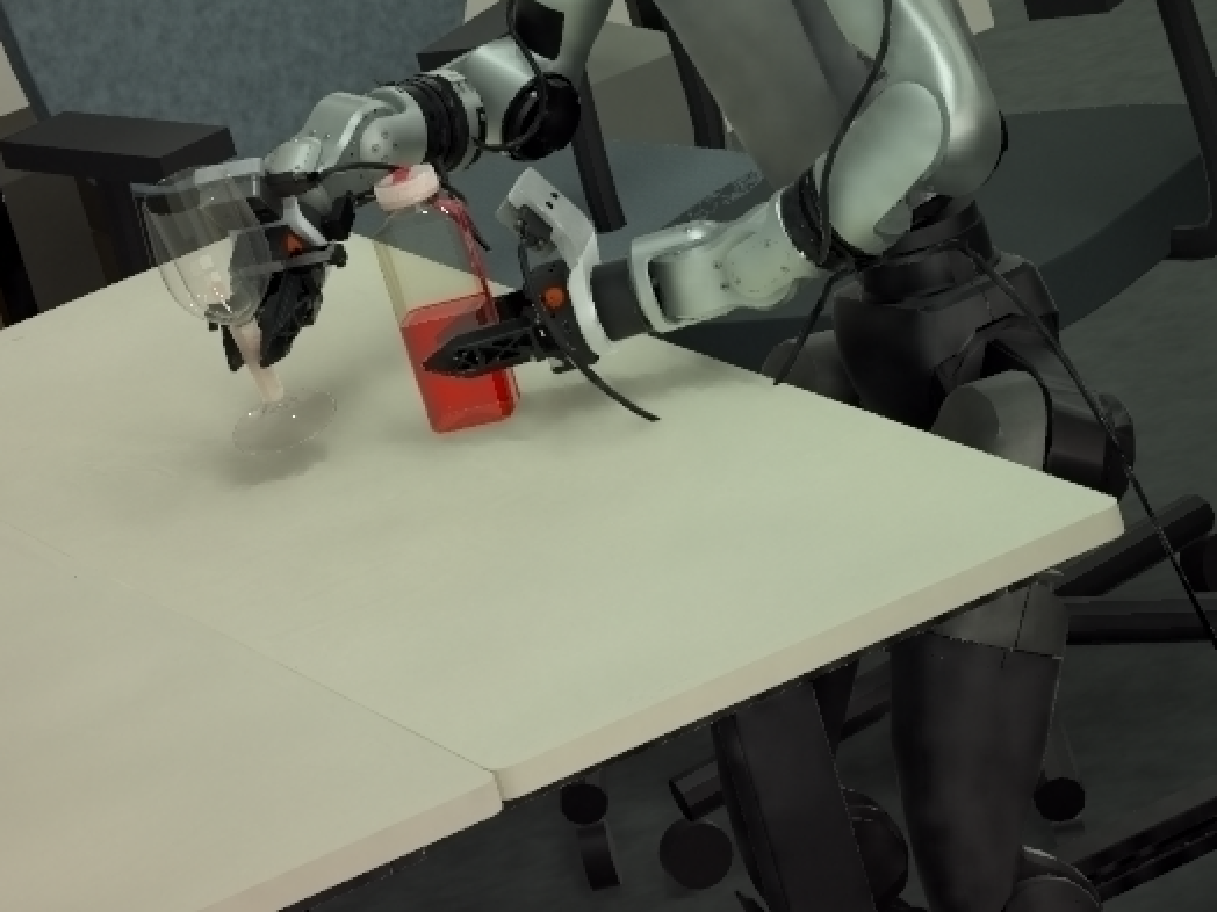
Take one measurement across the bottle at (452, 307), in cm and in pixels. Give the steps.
Physical span: about 6.0 cm
Edge pixels: (399, 324), (492, 295)
Span in pixels = sqrt((492 - 399)^2 + (324 - 295)^2) = 97 px
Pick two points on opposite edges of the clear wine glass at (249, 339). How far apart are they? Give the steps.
Physical span: about 18.7 cm
Edge pixels: (176, 172), (296, 445)
Span in pixels = sqrt((296 - 176)^2 + (445 - 172)^2) = 298 px
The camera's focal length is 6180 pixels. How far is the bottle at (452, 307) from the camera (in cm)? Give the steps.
Depth = focal length * physical span / span in pixels = 6180 * 6.0 / 97 = 382.3 cm
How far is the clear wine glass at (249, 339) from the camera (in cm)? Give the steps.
Depth = focal length * physical span / span in pixels = 6180 * 18.7 / 298 = 387.8 cm
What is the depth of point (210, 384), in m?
4.090
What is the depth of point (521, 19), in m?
4.061
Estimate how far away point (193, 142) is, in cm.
497.6
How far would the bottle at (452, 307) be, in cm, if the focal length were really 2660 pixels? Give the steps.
Depth = focal length * physical span / span in pixels = 2660 * 6.0 / 97 = 164.5 cm
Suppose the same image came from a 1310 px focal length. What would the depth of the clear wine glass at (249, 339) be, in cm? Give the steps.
Depth = focal length * physical span / span in pixels = 1310 * 18.7 / 298 = 82.2 cm
